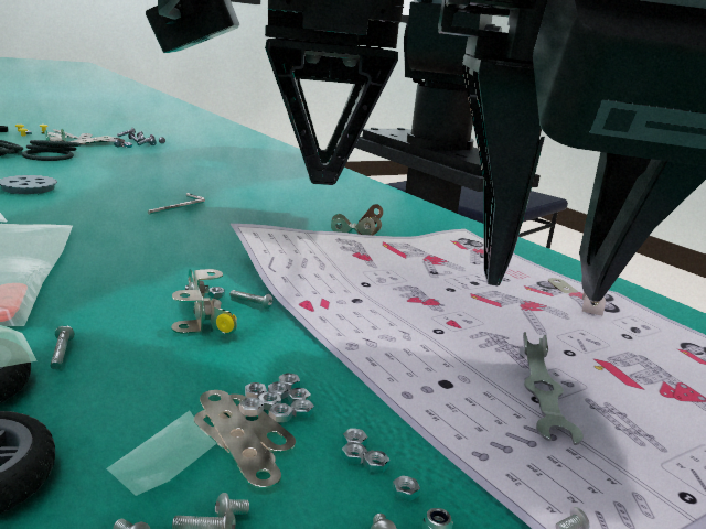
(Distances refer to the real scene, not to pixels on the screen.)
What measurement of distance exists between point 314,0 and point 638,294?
224mm

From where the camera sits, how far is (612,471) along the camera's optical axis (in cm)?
18.1

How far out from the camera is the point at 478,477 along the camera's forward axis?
0.569ft

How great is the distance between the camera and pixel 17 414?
166 millimetres

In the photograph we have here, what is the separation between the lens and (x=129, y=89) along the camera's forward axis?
3.296ft

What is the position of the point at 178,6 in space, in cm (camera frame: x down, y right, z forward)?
(-12.5, -8.5, 29.9)

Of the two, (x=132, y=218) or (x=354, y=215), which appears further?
(x=354, y=215)

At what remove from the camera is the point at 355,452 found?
180 millimetres

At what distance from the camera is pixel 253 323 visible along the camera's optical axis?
0.25 meters

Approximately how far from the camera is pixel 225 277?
298mm

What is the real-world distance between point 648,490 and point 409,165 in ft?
1.60

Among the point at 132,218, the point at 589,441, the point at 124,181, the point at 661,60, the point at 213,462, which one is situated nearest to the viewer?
the point at 661,60

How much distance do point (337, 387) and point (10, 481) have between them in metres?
0.10

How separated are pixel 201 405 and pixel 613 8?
0.515 ft

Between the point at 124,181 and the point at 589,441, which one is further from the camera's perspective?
the point at 124,181

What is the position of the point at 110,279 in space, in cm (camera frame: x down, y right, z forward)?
(0.7, -11.1, 28.2)

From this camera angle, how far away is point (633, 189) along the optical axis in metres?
0.19
